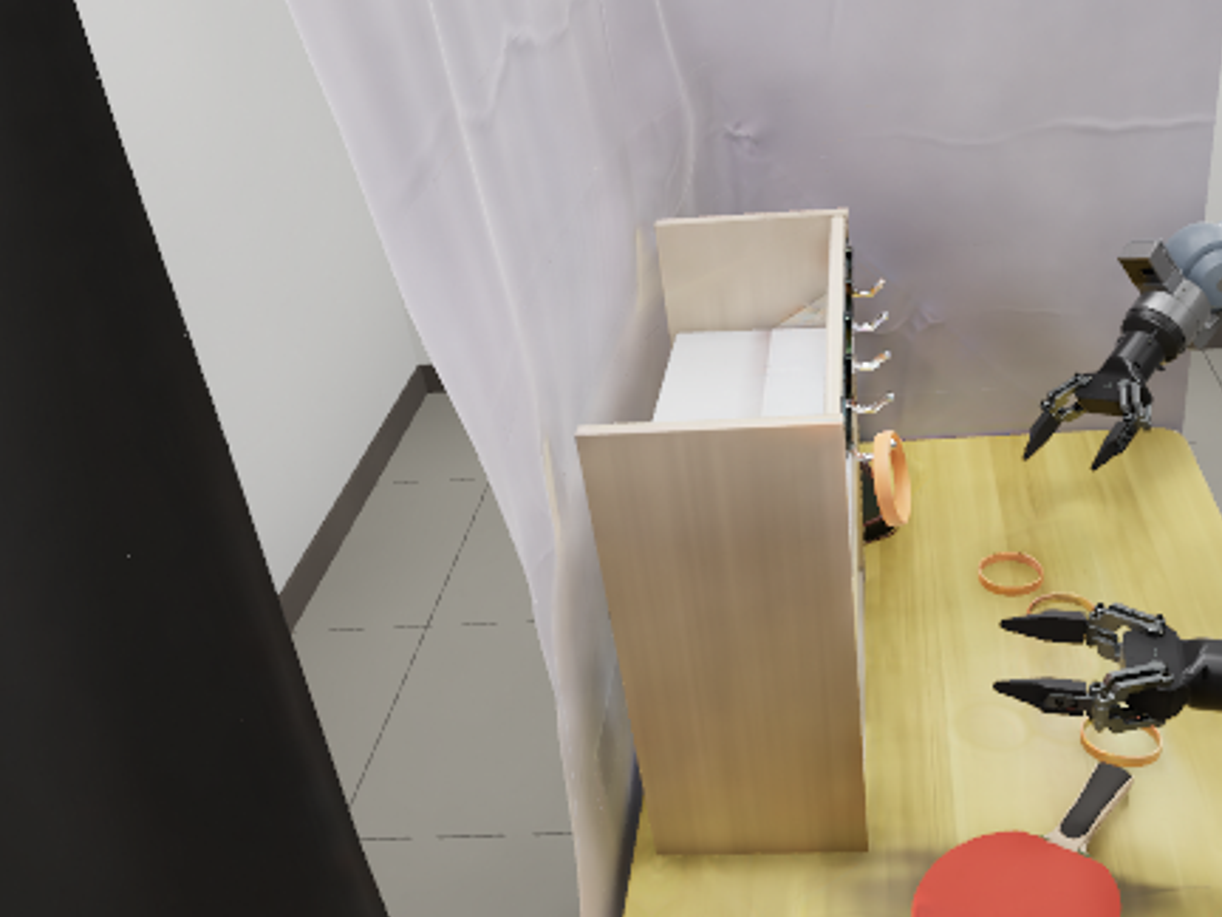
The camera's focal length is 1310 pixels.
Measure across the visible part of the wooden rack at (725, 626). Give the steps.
Real size ≈ 56.7 cm
Edges: (730, 215), (741, 854)
Apparent size = √((741 − 730)² + (854 − 215)²) = 639 px
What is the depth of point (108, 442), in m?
0.38
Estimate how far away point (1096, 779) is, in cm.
109.9
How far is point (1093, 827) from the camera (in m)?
1.06
